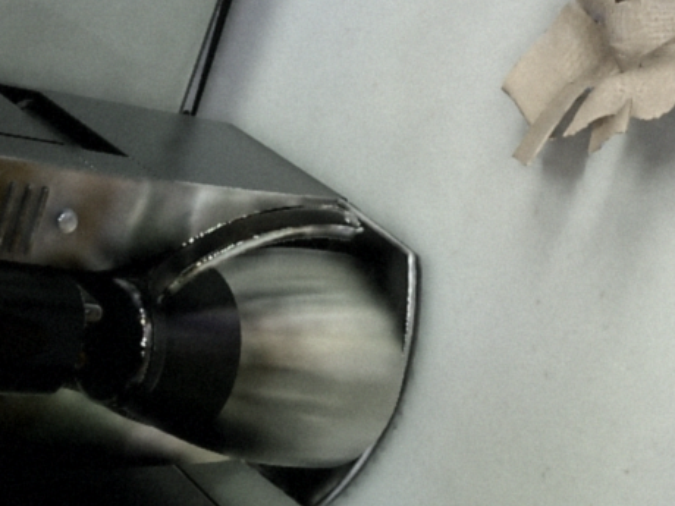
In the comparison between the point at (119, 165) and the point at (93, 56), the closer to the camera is the point at (119, 165).
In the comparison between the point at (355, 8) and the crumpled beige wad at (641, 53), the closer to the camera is the crumpled beige wad at (641, 53).
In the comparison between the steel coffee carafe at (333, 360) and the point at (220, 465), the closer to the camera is the steel coffee carafe at (333, 360).
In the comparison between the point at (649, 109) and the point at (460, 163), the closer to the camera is the point at (649, 109).
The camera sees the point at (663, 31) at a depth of 1020 mm.
